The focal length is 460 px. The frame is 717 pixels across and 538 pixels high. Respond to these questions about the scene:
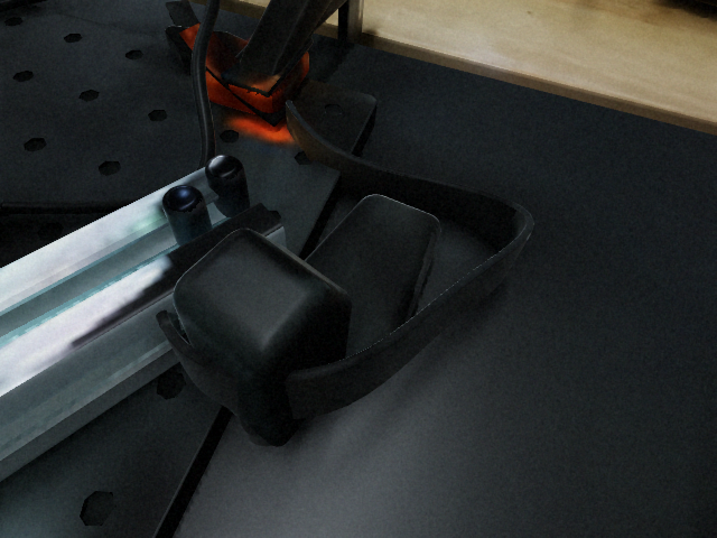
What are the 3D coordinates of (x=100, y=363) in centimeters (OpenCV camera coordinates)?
(-4.6, 1.7, 8.2)

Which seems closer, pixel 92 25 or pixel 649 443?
pixel 649 443

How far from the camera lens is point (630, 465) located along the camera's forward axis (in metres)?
0.107

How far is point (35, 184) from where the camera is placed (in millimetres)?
128

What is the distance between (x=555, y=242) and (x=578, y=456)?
64 millimetres

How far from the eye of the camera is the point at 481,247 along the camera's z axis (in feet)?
0.458

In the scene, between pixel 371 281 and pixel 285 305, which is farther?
pixel 371 281

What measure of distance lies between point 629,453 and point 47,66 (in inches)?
8.31

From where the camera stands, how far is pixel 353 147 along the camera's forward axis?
0.477 feet

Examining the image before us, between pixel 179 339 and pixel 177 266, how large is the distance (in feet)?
0.049

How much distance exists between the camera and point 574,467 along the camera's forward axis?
0.106 meters

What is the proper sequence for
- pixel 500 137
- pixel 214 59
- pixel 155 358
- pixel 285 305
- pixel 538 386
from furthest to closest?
pixel 500 137 > pixel 214 59 > pixel 538 386 > pixel 155 358 > pixel 285 305

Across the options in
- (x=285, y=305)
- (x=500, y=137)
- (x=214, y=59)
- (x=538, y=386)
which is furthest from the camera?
(x=500, y=137)

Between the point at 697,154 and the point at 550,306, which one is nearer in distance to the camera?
the point at 550,306

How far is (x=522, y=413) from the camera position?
0.368ft

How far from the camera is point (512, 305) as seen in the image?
12.9 centimetres

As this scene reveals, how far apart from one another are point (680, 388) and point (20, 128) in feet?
0.663

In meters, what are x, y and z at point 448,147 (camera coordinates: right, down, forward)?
(0.032, -0.043, 0.163)

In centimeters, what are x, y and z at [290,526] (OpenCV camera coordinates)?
(-1.4, 5.4, 9.6)

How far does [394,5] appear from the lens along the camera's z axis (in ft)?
0.760

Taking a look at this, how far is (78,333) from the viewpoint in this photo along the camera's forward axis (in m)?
0.077

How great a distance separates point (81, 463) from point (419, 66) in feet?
0.578

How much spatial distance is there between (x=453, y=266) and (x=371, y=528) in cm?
7.2
